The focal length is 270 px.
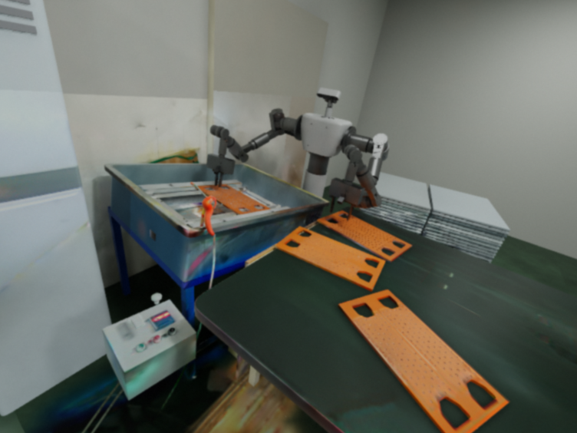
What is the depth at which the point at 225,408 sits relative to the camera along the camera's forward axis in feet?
4.332

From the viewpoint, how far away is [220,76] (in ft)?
6.335

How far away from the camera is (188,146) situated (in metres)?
1.998

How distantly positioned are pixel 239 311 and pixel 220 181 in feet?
3.331

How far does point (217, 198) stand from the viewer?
63.64 inches

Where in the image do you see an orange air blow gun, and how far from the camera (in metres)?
(209, 209), 1.030 metres

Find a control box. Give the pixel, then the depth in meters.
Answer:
[156,338], 0.943 meters

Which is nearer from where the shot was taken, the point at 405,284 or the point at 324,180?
the point at 405,284

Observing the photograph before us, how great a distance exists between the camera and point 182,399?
1.329 m

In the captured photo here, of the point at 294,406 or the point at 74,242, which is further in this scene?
the point at 294,406

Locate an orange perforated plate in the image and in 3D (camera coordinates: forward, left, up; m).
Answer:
(367,233), at (1.444, -0.419, -0.091)

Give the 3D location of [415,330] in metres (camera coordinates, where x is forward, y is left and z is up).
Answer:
(0.892, -0.415, -0.373)

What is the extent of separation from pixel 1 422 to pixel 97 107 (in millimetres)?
1492

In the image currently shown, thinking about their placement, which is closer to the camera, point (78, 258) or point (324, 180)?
point (78, 258)

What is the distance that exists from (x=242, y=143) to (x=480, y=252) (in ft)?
6.540

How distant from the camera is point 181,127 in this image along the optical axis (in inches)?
74.63

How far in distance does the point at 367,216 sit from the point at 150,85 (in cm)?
151.7

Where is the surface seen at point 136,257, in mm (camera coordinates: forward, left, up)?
(1987, 1110, -299)

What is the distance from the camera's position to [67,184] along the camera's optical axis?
3.396ft

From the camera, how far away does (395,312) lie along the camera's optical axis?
0.954 metres
